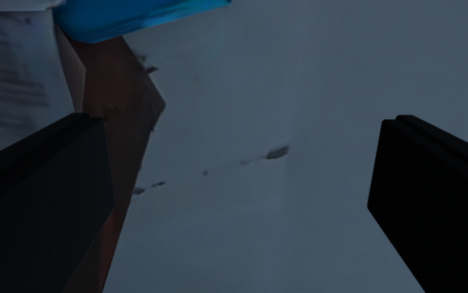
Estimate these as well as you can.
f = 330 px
Q: Still short of the spot at (x=100, y=11) after the jaws advance 0.3 meters straight ahead?
A: No.
Q: Would moving the gripper 0.13 meters in its pointing direction leave it still before the spot at (x=58, y=75)?
A: No.
Q: Lateral offset direction of the spot at (x=58, y=75) relative to the TCP: left or right?
A: Left.
Q: which direction should the robot hand go, and how much, to face the spot at (x=100, y=11) straight on
Report lengths in metres.
A: Left: 0.077 meters; up: 0.034 meters.
Q: Determine if the spot at (x=10, y=141) is positioned left of the end effector.
A: Yes.
